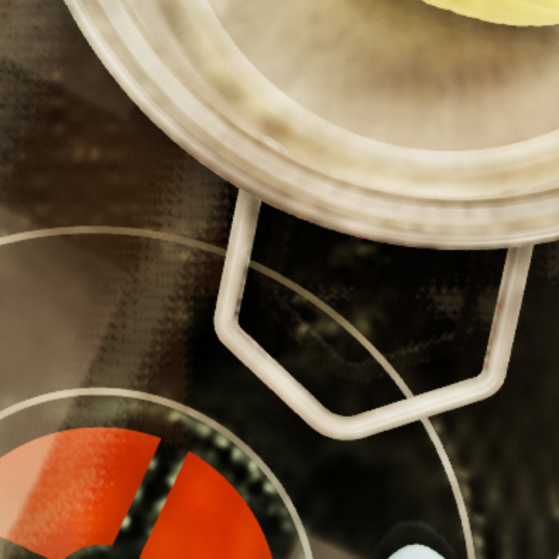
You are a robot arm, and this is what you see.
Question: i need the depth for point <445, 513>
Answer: 15.6 centimetres

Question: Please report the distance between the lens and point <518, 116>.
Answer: 15.0 centimetres

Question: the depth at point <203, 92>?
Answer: 13.7 centimetres

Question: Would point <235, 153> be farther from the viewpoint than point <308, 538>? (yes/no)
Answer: No

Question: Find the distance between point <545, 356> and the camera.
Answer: 15.3 centimetres

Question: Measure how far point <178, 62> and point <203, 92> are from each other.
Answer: 0.5 centimetres

